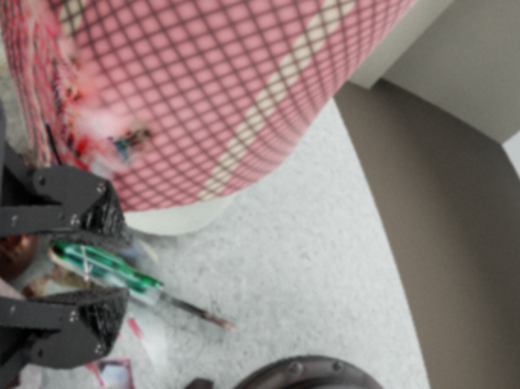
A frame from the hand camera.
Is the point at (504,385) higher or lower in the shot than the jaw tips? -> In the shot, the point at (504,385) appears lower than the jaw tips.
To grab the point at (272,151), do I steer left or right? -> For the point at (272,151), it's right.
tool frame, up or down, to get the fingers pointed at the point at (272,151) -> Move the gripper up.
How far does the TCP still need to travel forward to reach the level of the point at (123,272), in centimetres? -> Roughly 8.0 centimetres ahead of the tips.
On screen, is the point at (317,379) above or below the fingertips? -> In the picture, the point at (317,379) is below the fingertips.
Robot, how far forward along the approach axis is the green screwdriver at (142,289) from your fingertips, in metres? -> 0.084 metres from the fingertips.
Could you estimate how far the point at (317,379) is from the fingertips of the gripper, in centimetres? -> That's about 16.3 centimetres.
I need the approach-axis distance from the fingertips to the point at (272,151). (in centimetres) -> About 3.2 centimetres along the axis.
